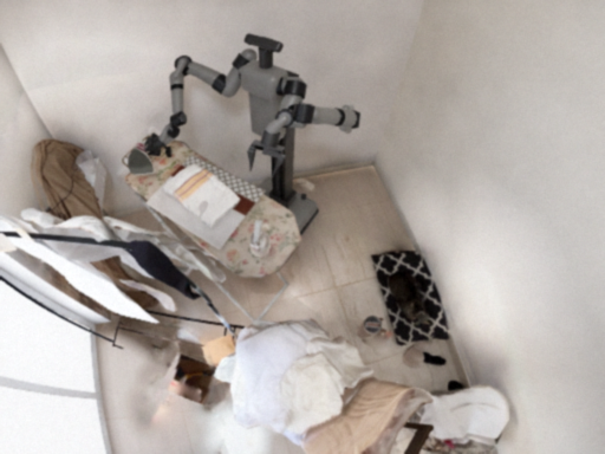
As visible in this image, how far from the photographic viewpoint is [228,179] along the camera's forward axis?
1.419 metres

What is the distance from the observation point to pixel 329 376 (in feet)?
3.633

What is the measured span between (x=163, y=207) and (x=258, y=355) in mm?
784

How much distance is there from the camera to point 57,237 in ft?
1.933

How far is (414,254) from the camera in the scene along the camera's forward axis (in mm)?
2283

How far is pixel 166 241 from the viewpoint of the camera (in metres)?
0.704

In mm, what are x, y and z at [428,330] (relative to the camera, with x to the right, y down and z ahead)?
(883, 726, 1982)

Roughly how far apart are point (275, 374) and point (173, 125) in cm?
115.9

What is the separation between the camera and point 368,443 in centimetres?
80.2

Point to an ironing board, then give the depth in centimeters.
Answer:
(236, 245), 125.4 centimeters

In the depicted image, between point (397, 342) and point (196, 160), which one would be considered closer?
point (196, 160)

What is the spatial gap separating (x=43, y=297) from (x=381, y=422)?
5.951 feet

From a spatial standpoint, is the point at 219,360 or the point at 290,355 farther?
the point at 219,360

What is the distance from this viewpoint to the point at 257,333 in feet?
4.326

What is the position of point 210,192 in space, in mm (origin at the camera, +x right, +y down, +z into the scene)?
(-416, -158, 1368)

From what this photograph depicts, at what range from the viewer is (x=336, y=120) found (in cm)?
100.2

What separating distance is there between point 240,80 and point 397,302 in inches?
65.41

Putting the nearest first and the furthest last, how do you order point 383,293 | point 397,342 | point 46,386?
point 46,386, point 397,342, point 383,293

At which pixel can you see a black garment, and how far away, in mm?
[169, 273], 688 mm
